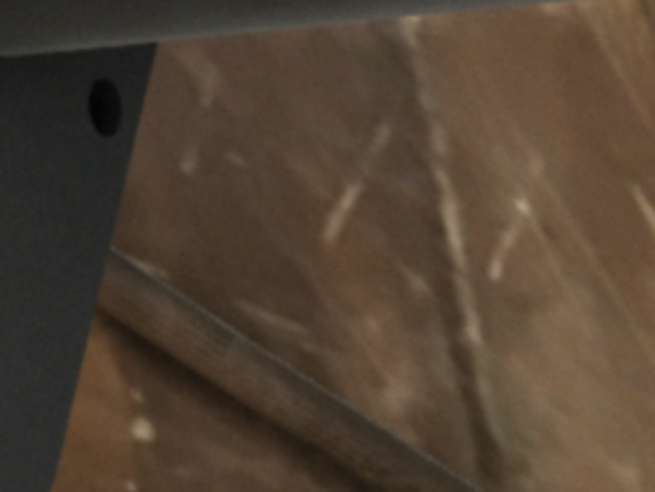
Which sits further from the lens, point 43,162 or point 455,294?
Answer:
Point 455,294.
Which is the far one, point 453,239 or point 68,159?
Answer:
Point 453,239.
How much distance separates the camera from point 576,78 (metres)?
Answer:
Approximately 0.624 m.
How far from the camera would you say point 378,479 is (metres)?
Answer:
Approximately 0.574 m.
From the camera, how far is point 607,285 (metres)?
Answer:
Approximately 0.609 m.
